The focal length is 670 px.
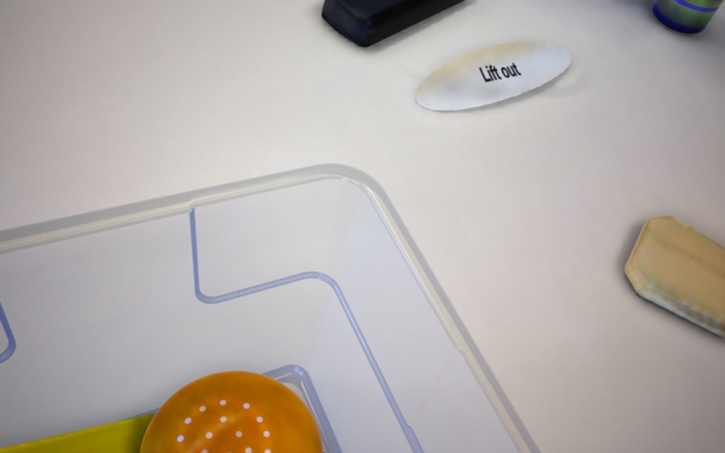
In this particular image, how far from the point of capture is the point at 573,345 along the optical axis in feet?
1.173

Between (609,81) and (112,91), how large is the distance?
363 mm

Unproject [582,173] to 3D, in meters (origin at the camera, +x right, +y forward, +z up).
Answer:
(0.146, 0.446, 0.035)

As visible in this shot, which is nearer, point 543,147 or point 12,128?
point 12,128

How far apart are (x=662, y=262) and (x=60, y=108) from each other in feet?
1.202

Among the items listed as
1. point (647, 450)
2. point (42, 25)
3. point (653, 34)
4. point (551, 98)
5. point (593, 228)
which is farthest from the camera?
point (653, 34)

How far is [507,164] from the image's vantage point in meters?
0.438

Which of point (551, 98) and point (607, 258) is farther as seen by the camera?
point (551, 98)

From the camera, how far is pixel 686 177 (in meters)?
0.463

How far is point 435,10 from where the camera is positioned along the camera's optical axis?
20.80 inches

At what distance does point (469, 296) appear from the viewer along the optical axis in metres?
0.366

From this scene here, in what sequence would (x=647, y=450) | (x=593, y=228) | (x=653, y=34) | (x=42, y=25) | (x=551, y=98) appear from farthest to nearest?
(x=653, y=34) > (x=551, y=98) > (x=42, y=25) > (x=593, y=228) > (x=647, y=450)

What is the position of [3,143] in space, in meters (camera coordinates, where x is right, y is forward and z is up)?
(-0.201, 0.375, 0.047)

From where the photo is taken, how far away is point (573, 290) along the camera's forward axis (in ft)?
1.251

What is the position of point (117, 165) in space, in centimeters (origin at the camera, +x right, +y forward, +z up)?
(-13.8, 38.0, 3.4)

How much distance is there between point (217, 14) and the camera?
1.590 feet

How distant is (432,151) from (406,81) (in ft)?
0.228

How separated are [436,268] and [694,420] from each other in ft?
0.498

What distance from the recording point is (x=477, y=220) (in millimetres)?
402

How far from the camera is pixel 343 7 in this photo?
1.583ft

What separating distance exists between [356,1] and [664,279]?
282 millimetres

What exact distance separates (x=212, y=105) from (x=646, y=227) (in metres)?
0.279
